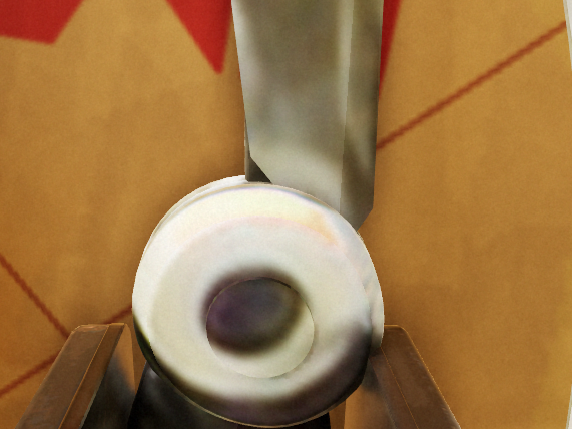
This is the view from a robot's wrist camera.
Question: I want the one farther from the camera, point (48, 225) or point (397, 365).
Answer: point (48, 225)

Question: distance point (85, 240) and point (397, 365)
In centimetres, please.
Answer: 5.0

Question: What's the distance to point (134, 190) from the camera position, in centimetres?
Answer: 8.7

